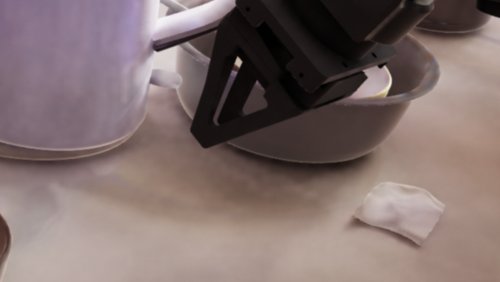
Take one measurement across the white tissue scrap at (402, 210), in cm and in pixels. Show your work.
True span ~ 5.2 cm
Endpoints: (367, 195), (435, 224)
Span in the image = sqrt((435 - 367)**2 + (224 - 195)**2) = 74 px
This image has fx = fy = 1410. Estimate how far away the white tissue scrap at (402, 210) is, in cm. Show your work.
Depth = focal length * true span / span in the image = 1410 * 5.2 / 74 = 99.1 cm
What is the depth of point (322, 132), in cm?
102.8
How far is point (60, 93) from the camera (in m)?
0.941
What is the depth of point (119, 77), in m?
0.960
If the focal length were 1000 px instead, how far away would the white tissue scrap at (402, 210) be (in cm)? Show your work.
Depth = focal length * true span / span in the image = 1000 * 5.2 / 74 = 70.3 cm
